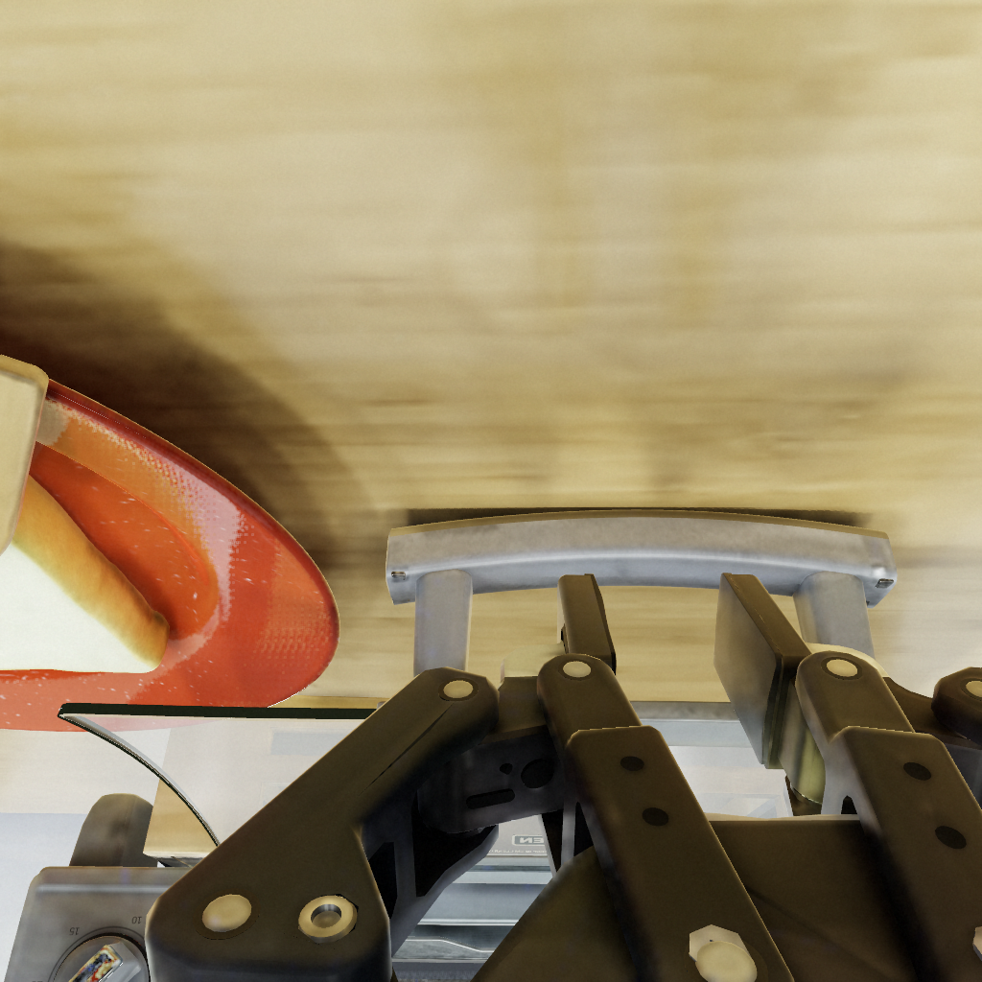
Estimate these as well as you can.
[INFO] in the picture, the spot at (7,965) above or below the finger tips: Below
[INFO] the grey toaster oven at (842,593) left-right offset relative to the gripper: Right: 5 centimeters
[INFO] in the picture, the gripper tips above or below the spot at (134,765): Above
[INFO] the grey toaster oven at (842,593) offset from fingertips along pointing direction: 4 centimeters
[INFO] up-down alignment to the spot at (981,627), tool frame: Down: 6 centimeters
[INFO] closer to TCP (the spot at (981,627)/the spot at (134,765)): The spot at (981,627)
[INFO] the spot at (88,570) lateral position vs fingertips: Left: 15 centimeters
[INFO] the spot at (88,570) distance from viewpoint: 24 centimeters
